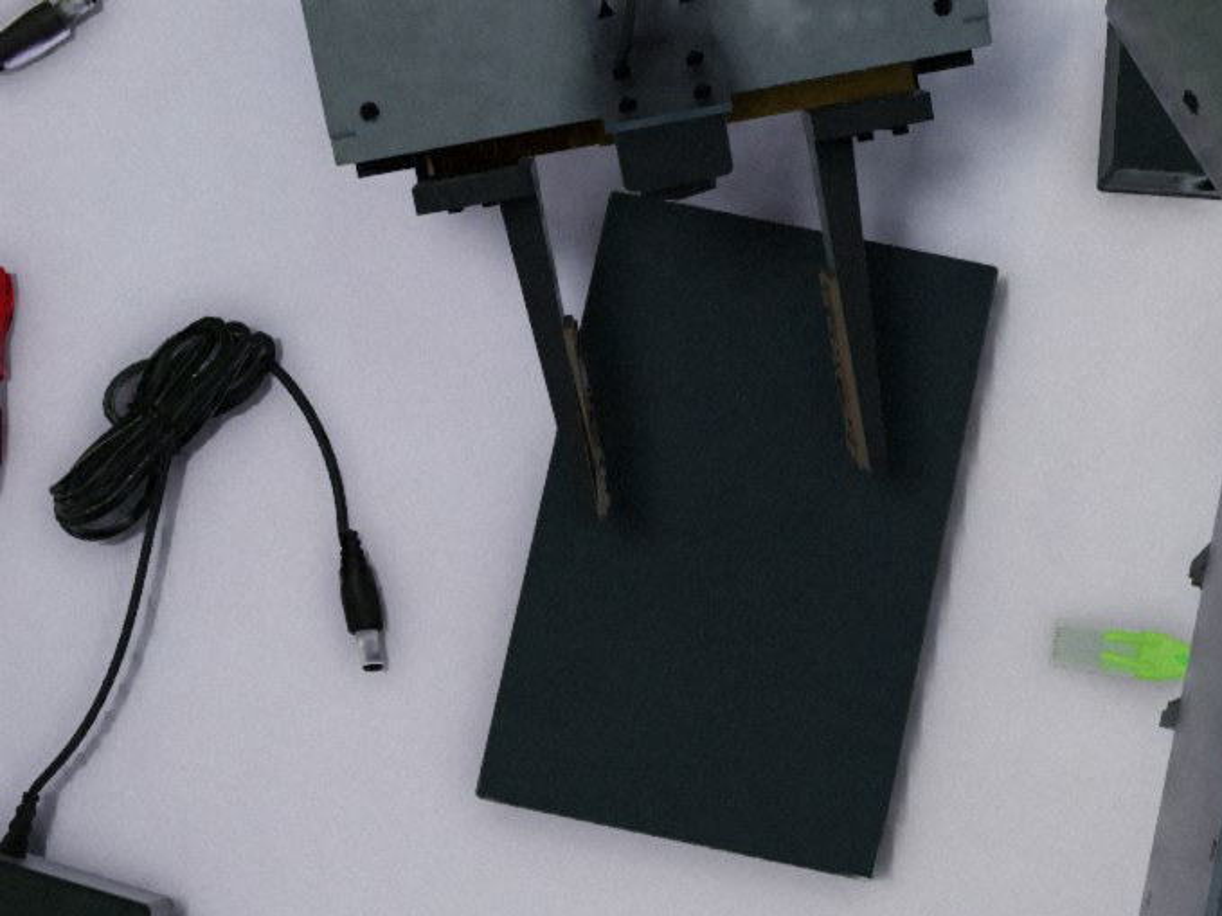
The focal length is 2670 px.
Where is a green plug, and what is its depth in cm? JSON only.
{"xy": [1111, 646], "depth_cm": 67.4}
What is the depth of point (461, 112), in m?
0.589
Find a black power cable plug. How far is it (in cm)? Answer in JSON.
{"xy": [366, 616], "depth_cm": 68.2}
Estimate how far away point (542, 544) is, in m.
0.668
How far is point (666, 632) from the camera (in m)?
0.665
